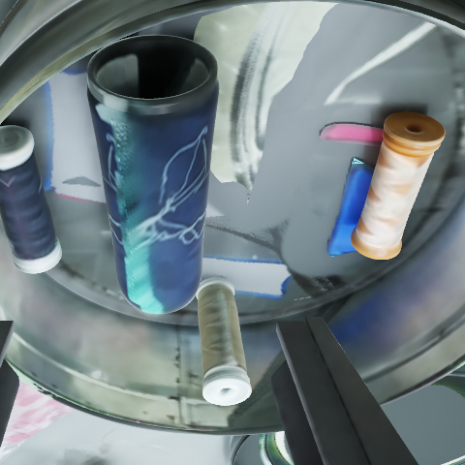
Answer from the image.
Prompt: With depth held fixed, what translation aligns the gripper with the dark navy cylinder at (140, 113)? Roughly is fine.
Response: 0 centimetres to the left and 6 centimetres up

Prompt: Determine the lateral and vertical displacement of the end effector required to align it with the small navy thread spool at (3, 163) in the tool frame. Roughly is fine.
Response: 5 centimetres to the left and 4 centimetres up

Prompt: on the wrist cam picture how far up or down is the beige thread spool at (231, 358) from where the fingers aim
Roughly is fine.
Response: 5 centimetres down

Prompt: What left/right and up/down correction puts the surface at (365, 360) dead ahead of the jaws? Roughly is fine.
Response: 9 centimetres to the right and 6 centimetres down

